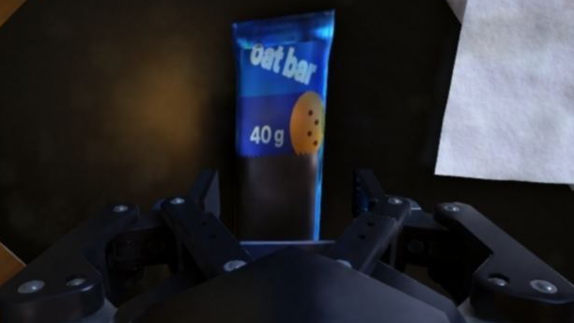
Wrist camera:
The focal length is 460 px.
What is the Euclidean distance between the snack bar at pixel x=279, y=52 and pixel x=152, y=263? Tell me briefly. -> Just about 10.5 cm.
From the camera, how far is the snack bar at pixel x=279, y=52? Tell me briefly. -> 20.3 cm or so.
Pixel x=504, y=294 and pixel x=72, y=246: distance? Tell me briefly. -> approx 11.5 cm
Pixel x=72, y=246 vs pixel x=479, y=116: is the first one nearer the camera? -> Yes.
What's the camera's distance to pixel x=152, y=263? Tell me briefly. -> 15.8 cm from the camera.
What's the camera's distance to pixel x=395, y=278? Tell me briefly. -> About 11.9 cm.
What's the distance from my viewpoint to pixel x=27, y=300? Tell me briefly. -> I'd estimate 10.5 cm.
